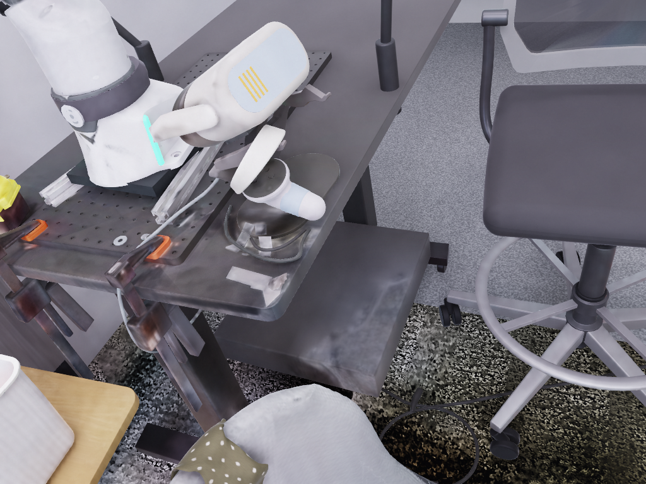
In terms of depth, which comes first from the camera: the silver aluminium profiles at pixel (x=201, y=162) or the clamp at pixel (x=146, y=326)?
clamp

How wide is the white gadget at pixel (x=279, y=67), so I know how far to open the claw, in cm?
8.1

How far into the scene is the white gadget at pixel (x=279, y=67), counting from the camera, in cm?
65.1

